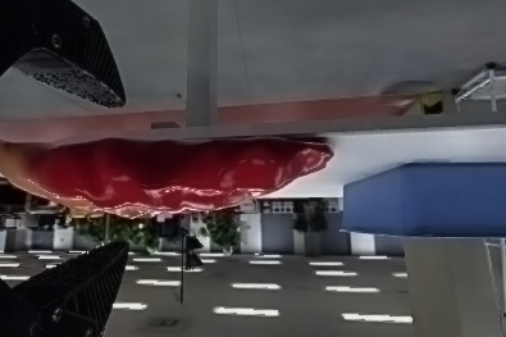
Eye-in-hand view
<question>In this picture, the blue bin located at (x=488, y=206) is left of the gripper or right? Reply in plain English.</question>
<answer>Pretty sure it's right.</answer>
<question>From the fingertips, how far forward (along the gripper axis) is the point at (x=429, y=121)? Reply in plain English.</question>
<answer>0.06 m forward.</answer>
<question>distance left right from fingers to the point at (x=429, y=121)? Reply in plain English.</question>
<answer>My estimate is 0.20 m to the right.</answer>
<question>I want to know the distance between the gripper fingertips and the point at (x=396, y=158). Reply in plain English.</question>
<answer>It's 0.24 m.</answer>
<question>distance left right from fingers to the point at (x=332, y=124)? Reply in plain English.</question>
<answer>0.13 m to the right.</answer>
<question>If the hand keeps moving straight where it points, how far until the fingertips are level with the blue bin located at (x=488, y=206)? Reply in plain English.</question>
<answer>Close to 0.15 m.</answer>
